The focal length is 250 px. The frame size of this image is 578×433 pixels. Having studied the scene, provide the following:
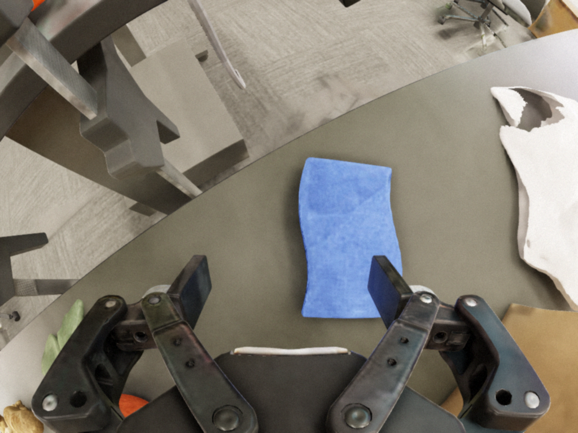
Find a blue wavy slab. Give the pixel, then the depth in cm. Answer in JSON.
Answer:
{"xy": [349, 205], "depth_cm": 16.9}

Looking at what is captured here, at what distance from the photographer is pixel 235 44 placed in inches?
43.46

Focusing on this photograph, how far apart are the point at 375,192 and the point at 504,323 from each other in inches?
7.30

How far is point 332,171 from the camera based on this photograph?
0.174m

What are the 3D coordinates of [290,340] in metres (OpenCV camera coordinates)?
(0.001, 0.092, 0.171)

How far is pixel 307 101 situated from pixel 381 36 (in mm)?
695

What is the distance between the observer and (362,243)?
0.163m

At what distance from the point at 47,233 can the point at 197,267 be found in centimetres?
150.9

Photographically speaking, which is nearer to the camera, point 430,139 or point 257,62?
point 430,139

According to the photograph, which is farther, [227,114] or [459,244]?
[227,114]

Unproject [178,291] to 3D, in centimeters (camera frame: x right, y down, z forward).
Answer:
(-4.4, 3.0, 9.1)

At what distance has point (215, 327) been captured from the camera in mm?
173

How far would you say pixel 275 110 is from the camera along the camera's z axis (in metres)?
1.017

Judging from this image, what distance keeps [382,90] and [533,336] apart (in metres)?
1.180

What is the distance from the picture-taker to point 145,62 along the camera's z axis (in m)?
0.781

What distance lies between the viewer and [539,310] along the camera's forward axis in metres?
0.130

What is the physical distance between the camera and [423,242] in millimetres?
185

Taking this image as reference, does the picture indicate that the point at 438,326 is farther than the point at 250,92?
No
